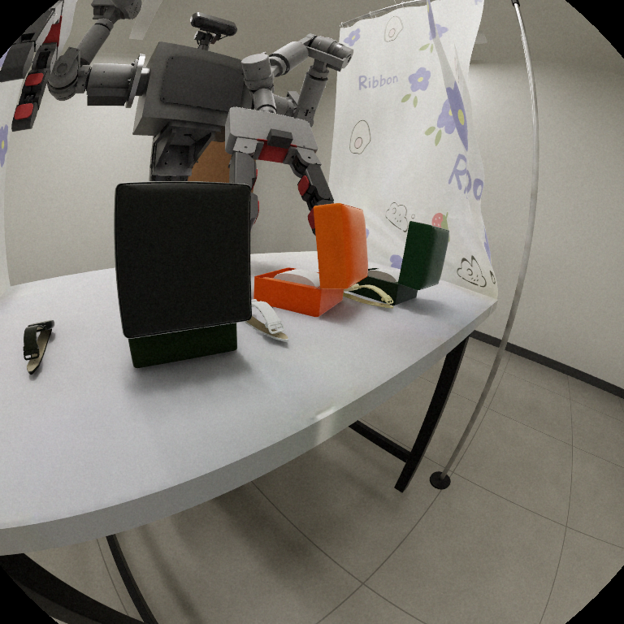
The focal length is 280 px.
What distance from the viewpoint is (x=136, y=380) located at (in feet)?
0.609

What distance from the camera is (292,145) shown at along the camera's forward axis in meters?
0.449

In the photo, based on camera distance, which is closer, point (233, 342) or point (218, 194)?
point (218, 194)

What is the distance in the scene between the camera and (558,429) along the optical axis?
104.7 cm

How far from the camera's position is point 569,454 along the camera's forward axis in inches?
33.56

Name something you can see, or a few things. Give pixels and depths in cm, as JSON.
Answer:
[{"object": "white wristwatch", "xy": [270, 327], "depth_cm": 27.3}, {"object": "black wristwatch", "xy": [32, 344], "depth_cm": 16.0}, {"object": "pale yellow-green wristwatch", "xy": [358, 299], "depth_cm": 44.5}]

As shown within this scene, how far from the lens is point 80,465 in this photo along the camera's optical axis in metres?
0.099

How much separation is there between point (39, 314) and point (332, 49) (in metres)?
0.914

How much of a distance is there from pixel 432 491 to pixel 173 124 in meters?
1.444

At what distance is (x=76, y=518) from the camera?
0.072 meters

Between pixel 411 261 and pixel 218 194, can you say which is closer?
pixel 218 194

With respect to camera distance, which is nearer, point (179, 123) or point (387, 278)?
point (387, 278)

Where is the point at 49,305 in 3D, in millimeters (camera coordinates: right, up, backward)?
(-413, 10, -298)

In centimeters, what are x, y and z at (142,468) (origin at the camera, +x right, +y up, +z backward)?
(-9.2, -8.5, -11.4)

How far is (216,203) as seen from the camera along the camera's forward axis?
17.3 centimetres

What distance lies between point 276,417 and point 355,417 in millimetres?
69

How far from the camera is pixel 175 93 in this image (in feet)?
1.619

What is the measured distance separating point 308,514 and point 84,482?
34.11 inches
